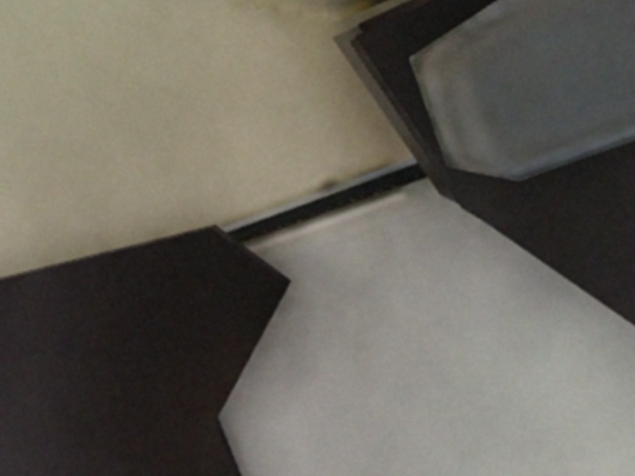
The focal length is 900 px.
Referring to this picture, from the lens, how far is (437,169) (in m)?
0.138

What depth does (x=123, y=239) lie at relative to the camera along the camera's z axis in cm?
16.2

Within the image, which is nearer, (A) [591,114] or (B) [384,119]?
(A) [591,114]

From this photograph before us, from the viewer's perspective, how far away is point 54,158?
0.526 ft

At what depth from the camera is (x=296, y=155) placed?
153mm

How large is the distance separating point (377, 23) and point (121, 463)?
9.4 cm

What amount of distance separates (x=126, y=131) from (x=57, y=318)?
0.119 ft

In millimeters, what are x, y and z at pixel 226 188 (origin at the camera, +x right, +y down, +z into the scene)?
(-16, -9, 156)

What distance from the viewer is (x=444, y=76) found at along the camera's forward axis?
100 millimetres

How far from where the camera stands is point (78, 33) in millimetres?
154

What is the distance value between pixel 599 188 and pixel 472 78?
3.9 centimetres

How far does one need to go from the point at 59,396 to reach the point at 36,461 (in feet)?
0.050

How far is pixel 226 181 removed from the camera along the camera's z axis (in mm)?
156

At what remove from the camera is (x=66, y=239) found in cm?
16.4

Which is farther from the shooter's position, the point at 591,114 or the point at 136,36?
the point at 136,36

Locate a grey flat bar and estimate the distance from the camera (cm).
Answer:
[611, 85], 9.7 cm

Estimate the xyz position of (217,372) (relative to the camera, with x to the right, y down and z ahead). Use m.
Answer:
(-0.018, 0.024, 0.160)
